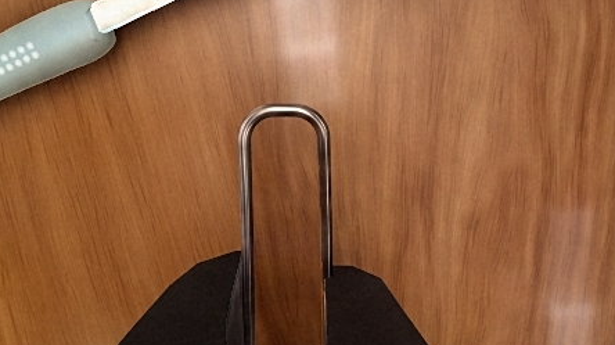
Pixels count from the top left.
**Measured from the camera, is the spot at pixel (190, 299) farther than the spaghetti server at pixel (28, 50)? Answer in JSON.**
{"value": false}

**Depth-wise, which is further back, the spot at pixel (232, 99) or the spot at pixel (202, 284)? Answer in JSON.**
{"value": "spot at pixel (232, 99)"}

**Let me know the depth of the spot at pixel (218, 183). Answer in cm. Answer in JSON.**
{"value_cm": 14.0}

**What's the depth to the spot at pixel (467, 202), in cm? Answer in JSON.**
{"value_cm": 14.4}

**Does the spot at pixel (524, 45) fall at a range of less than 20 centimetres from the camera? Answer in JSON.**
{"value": true}

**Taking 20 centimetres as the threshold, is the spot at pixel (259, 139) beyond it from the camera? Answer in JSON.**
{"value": false}

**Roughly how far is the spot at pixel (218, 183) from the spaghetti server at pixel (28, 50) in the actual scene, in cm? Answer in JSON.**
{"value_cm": 5.9}

